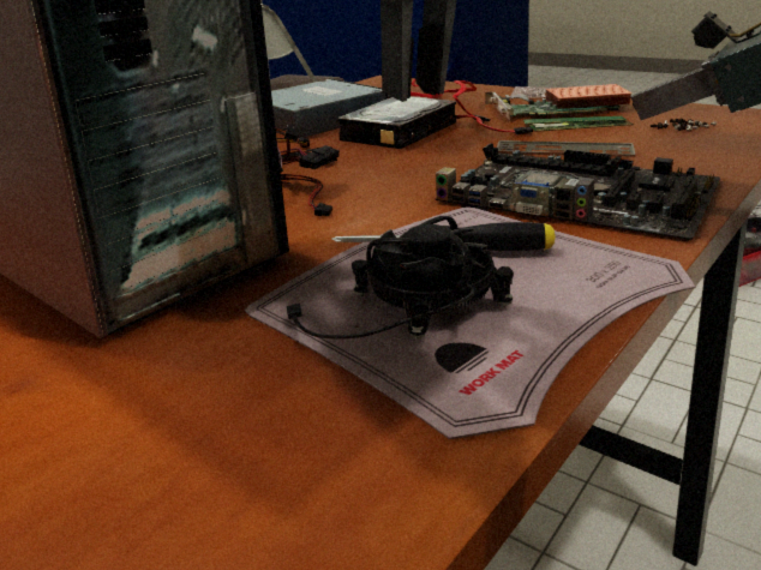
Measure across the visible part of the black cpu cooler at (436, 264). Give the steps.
Real span ≈ 10.1 cm
Edges: (355, 274), (491, 259)
Span in the image = √((491 − 355)² + (274 − 259)²) = 137 px
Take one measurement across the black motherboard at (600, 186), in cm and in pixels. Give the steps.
Real span ≈ 24.0 cm
Edges: (477, 167), (709, 203)
Span in the image = √((709 − 477)² + (203 − 167)²) = 235 px
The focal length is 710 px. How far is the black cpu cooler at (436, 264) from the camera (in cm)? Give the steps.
Depth = focal length × real span / span in the image = 710 × 10.1 / 137 = 52.3 cm
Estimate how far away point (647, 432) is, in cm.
147.9
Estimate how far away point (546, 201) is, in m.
0.652
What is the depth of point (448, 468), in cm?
36.2
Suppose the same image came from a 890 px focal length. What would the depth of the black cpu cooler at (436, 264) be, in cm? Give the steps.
Depth = focal length × real span / span in the image = 890 × 10.1 / 137 = 65.6 cm
